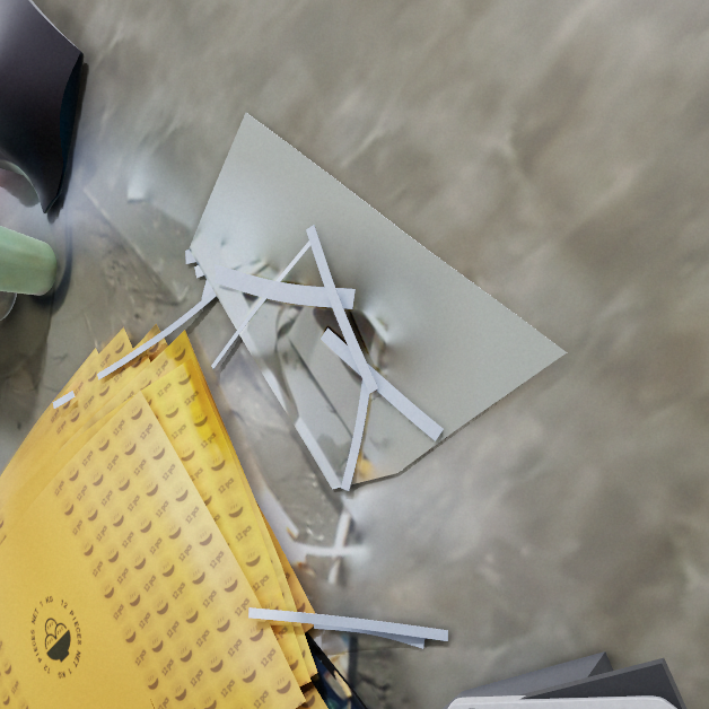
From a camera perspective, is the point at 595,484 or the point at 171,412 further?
the point at 171,412

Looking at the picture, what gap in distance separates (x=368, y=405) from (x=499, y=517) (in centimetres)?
16.8

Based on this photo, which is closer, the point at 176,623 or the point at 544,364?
the point at 544,364

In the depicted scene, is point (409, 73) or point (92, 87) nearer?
point (409, 73)

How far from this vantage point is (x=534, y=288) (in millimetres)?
568

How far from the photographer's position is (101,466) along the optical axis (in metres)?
0.78

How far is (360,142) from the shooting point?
2.242 feet

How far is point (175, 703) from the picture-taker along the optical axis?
0.67 m

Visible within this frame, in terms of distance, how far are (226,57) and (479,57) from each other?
320 mm

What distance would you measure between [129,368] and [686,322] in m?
0.62

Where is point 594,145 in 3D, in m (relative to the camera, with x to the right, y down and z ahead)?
(0.202, -0.172, 0.560)

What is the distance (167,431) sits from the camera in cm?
75.2

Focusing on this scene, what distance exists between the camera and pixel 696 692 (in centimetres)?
46.2

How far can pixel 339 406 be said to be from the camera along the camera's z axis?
2.147 ft

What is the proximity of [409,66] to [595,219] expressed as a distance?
0.25m

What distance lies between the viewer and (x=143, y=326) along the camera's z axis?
83.0cm

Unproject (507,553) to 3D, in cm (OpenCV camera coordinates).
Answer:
(13.6, 17.8, 55.0)

